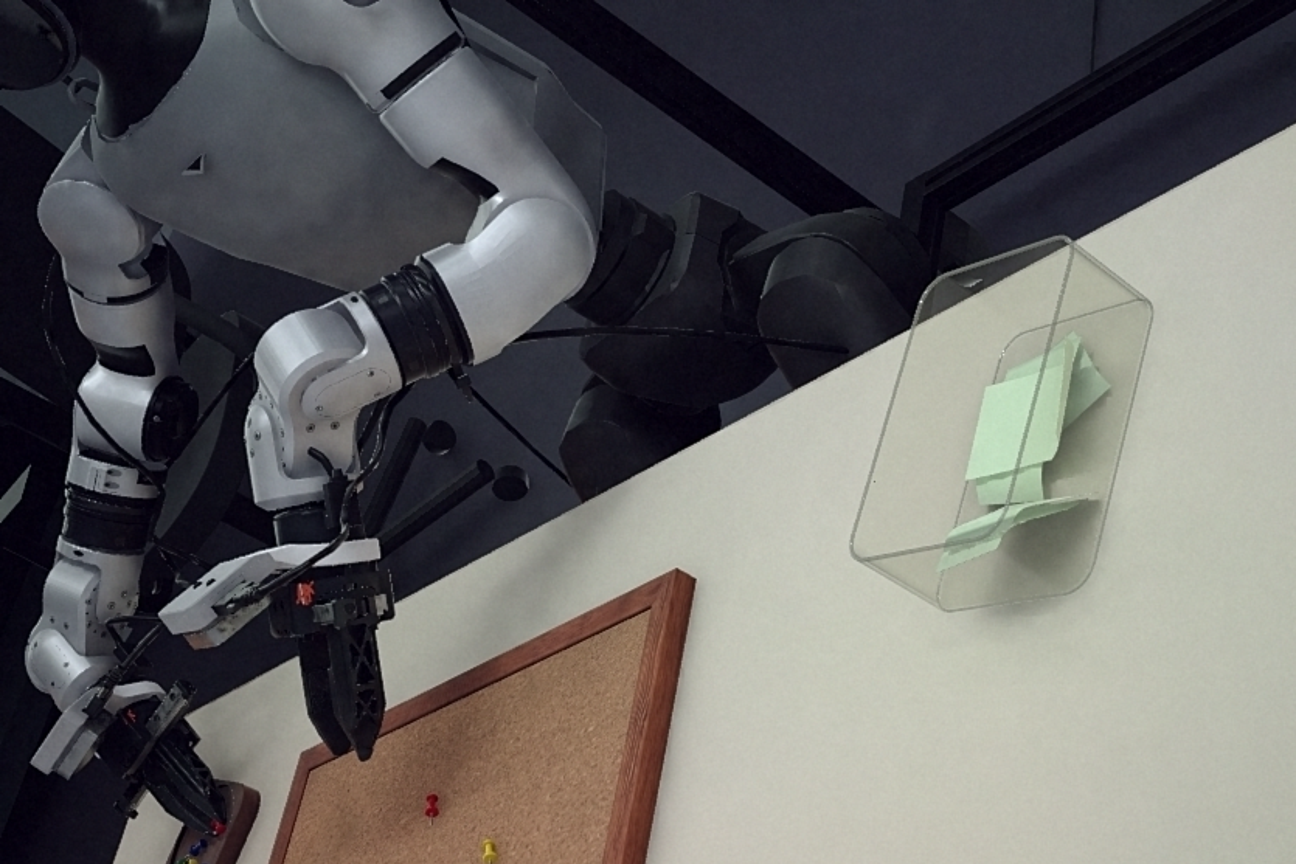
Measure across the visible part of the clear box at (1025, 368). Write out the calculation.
True size ≈ 17.3 cm
Opposite edges: (954, 612), (1064, 236)
Size in the image = sqrt((1064 - 954)^2 + (612 - 236)^2) = 392 px
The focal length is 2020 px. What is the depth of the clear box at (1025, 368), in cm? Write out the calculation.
Distance from the camera = focal length * true size / size in the image = 2020 * 17.3 / 392 = 89.1 cm
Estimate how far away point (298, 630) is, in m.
1.115
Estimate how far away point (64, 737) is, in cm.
135.6
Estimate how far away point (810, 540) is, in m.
1.031
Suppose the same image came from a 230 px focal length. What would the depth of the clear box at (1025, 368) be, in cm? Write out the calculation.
Distance from the camera = focal length * true size / size in the image = 230 * 17.3 / 392 = 10.2 cm
